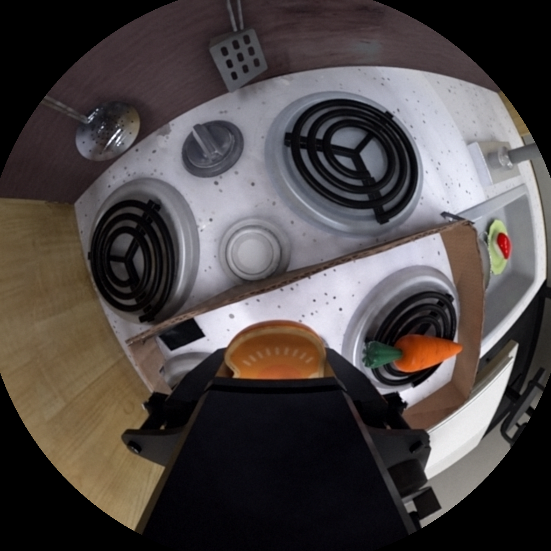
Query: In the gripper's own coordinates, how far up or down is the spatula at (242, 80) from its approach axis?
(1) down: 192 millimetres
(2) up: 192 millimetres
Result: 2
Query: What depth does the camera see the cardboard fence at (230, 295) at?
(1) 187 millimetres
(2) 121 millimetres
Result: 2
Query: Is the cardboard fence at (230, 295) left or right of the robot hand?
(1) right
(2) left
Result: 2
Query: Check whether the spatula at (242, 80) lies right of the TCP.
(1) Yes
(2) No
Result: 2
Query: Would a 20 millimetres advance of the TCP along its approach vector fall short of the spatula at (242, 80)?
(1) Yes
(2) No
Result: 2
